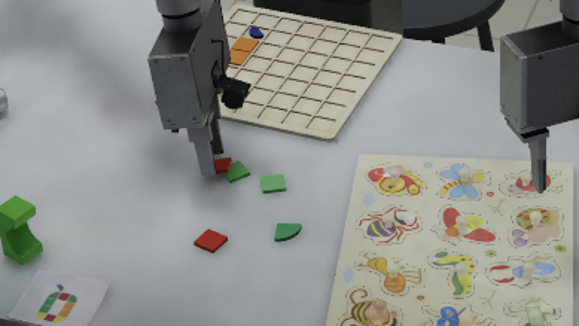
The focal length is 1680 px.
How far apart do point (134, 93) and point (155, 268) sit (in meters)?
0.317

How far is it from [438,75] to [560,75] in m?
0.419

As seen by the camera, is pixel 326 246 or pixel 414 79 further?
pixel 414 79

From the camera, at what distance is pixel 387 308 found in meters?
1.624

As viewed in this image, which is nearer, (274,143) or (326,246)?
(326,246)

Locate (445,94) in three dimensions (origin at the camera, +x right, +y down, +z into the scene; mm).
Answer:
(178, -78, 1913)

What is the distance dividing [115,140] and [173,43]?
0.221m

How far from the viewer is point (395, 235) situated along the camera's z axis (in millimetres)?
1710

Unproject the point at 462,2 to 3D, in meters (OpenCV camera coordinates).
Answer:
(0.266, -0.247, 2.586)

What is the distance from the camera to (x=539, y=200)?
1.743m

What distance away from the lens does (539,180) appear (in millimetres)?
1614

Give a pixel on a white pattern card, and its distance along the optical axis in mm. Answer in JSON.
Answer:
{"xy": [84, 296], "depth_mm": 1669}

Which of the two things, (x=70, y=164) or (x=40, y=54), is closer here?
(x=70, y=164)

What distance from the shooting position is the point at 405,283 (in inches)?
65.03

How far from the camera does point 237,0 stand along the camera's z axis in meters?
3.503

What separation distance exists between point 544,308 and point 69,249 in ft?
1.600

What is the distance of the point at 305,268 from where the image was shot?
1.687 metres

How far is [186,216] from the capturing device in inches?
69.42
